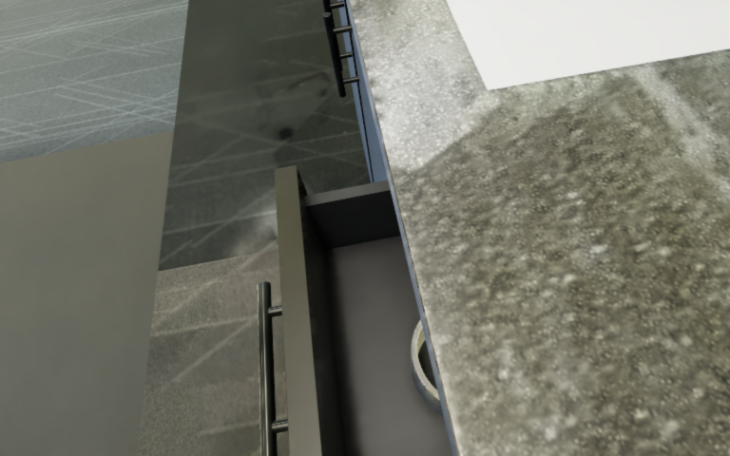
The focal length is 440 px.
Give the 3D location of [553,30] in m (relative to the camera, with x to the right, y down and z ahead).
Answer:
(0.164, -0.171, 0.379)

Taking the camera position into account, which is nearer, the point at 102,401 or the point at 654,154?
the point at 654,154

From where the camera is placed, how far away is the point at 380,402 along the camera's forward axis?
1.258 ft

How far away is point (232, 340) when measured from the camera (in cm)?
117.4

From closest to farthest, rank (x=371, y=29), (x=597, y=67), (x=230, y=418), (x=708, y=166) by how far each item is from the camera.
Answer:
(x=708, y=166) → (x=597, y=67) → (x=371, y=29) → (x=230, y=418)

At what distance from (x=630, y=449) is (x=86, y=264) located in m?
1.511

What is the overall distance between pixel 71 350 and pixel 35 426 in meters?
0.194

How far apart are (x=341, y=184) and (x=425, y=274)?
3.818 ft

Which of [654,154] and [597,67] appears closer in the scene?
[654,154]

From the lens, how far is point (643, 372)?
0.230 metres

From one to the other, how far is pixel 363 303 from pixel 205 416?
849mm

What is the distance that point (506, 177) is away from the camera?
30.6 centimetres

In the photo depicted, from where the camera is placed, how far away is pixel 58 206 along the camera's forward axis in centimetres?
149.2

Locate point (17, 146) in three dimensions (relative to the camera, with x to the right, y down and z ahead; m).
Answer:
(-1.343, -0.314, 1.686)

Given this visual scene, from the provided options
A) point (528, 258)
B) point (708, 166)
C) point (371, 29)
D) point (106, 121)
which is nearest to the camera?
point (528, 258)

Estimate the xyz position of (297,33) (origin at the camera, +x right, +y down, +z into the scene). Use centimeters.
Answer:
(-29.3, -83.8, 188.0)

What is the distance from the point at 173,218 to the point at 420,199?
1.295 m

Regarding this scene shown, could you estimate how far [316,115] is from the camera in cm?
160.2

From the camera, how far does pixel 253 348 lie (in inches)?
45.57

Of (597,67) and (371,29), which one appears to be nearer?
(597,67)

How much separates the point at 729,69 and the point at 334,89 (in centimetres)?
144.7

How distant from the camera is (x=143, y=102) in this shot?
1.746 metres

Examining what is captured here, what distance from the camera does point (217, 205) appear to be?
1426 mm
